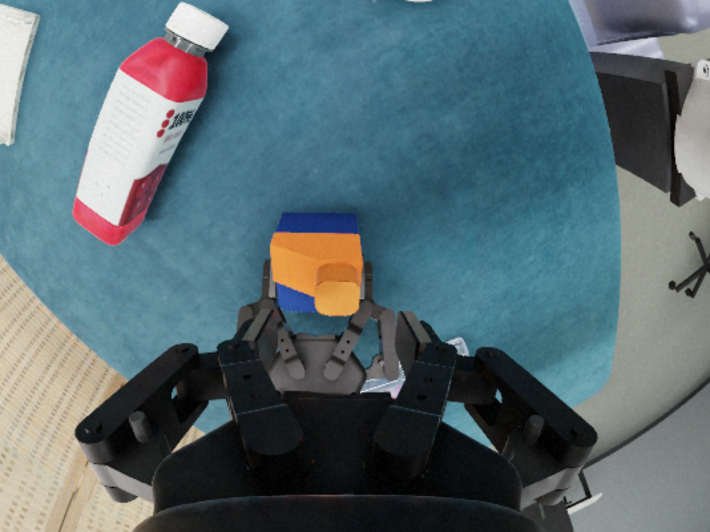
In this picture, how far from the camera is the white rectangular slab @ (8, 137) (inches)?
6.9
What's the camera depth reading for the orange toy block @ (338, 286) (inches)?
7.5
Work out how far the blue toy block @ (299, 220) is from the camera's viewpoint. Answer in inches.
9.9
